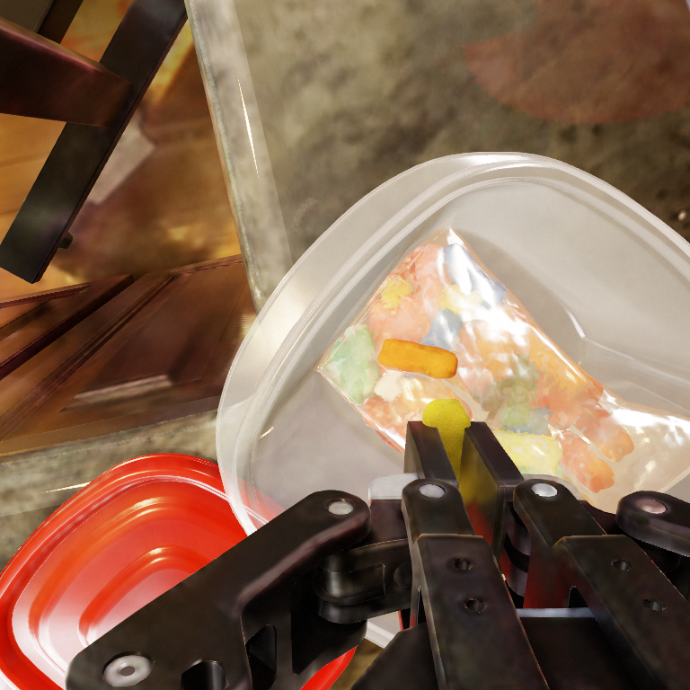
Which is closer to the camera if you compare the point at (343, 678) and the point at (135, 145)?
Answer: the point at (343, 678)
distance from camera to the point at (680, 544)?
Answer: about 4.3 inches
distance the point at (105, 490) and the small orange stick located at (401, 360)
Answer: about 5.6 inches
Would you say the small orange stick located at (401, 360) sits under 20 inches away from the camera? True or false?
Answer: true
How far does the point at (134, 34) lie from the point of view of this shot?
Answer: about 36.8 inches
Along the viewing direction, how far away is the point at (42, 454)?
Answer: about 11.5 inches
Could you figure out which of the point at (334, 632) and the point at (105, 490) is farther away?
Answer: the point at (105, 490)
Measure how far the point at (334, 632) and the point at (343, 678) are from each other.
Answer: about 9.3 inches
